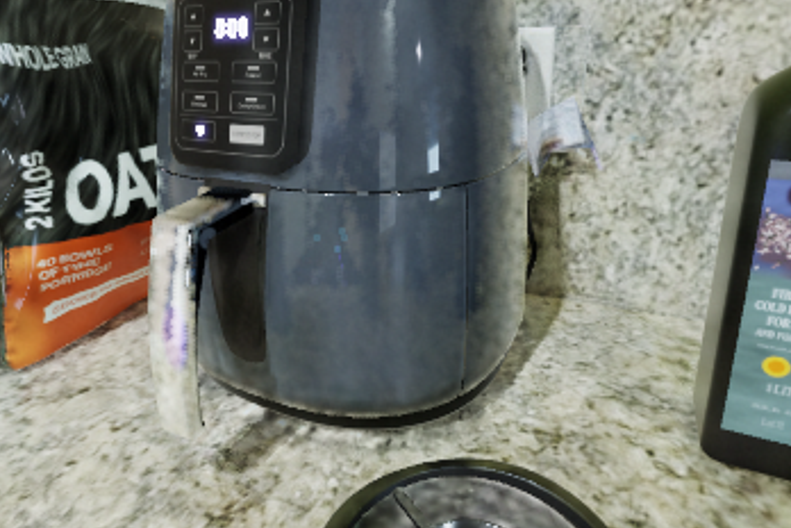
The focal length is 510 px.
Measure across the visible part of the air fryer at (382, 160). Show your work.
Physical size ≈ 24.8 cm
Endpoints: (156, 160), (527, 160)
Size in the image = 527 - 156 = 371 px
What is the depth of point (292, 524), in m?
0.279
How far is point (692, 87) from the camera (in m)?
0.436
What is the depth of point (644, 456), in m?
0.323
